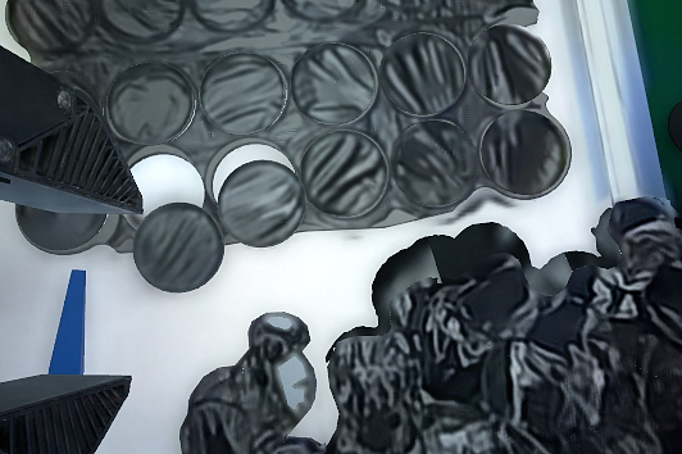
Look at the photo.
**Question:** How big is the sideways gap from the hand to the dark grey sheet @ x=78, y=23, and which way? Use a full sentence.
**Answer:** The lateral move that lines the hand up with the dark grey sheet @ x=78, y=23 is 6.3 centimeters to the left.

**Question:** In the camera on the hand, the dark grey disc @ x=160, y=254 is how much up or down from the gripper center line? Use a full sentence.
**Answer:** The up/down offset of the dark grey disc @ x=160, y=254 from the tool axis, in the gripper's own frame, is 2.3 centimeters up.

**Question:** L/R offset to the surface at x=665, y=282 from the tips? Use a full sentence.
**Answer:** The horizontal offset in the image from the tool tip to the surface at x=665, y=282 is 19.8 centimeters to the right.

